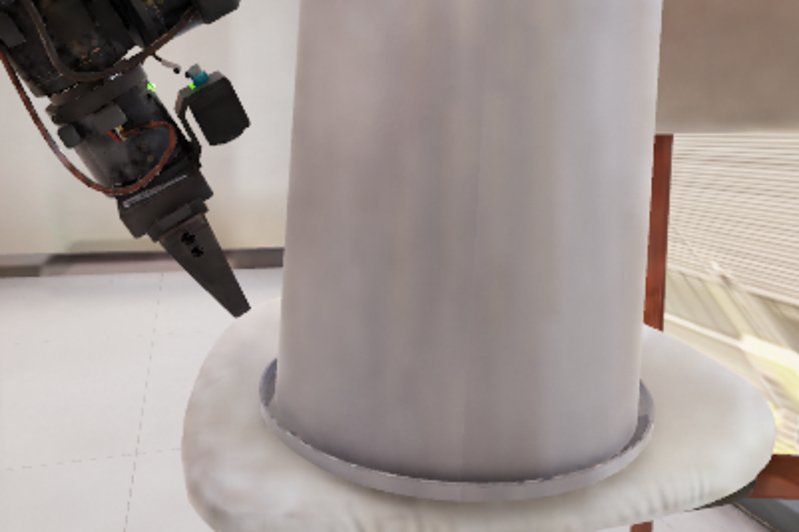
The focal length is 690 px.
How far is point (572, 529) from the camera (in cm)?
33.4
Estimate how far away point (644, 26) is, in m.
0.312
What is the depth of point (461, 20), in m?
0.279
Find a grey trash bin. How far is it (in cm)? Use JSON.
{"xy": [479, 359], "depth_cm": 30.3}
